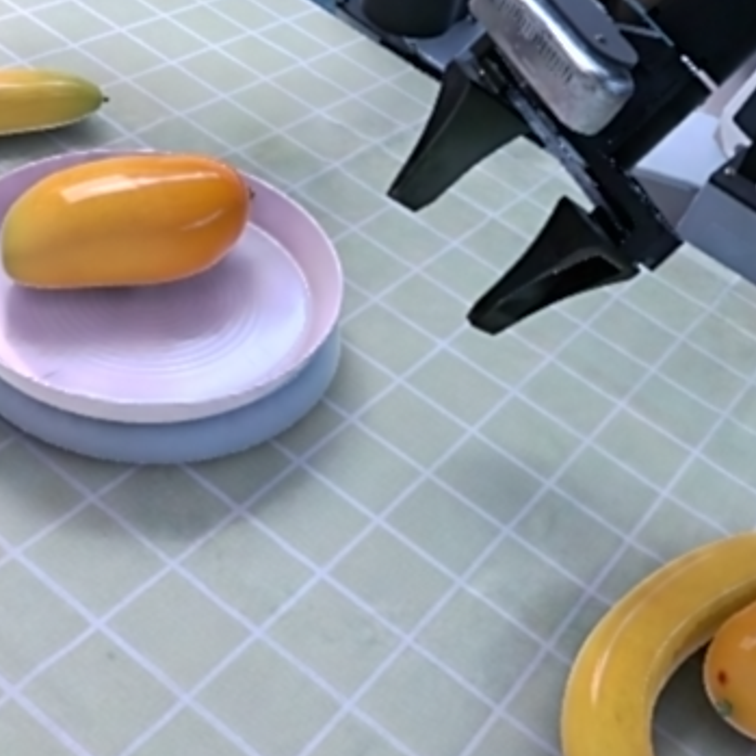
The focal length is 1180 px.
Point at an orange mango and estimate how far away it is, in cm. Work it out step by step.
Location: (161, 204)
Edge pixels: (2, 226), (248, 214)
Size in the image = sqrt((248 - 2)**2 + (226 - 214)**2) = 246 px
Physical size ~ 11.1 cm
Depth = focal length * physical size / size in the image = 1180 * 11.1 / 246 = 53.2 cm
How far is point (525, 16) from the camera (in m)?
0.439
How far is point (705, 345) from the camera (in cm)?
70.8
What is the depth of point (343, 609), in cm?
49.8
